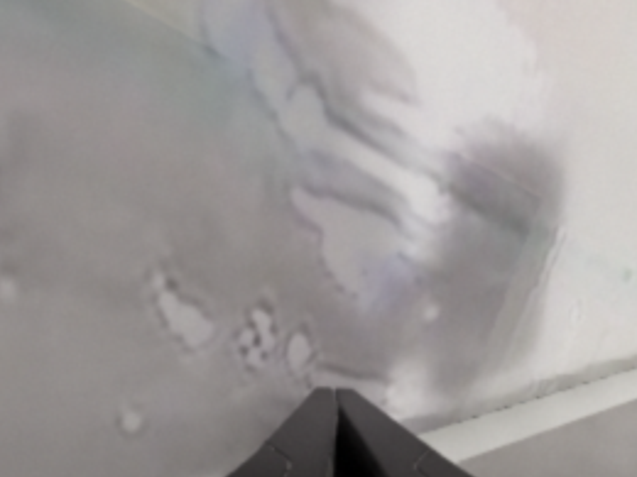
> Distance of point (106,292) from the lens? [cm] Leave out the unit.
8.7
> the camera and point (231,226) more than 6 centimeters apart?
yes
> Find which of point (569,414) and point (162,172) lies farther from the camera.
point (569,414)
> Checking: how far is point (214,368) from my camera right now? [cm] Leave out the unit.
9.9
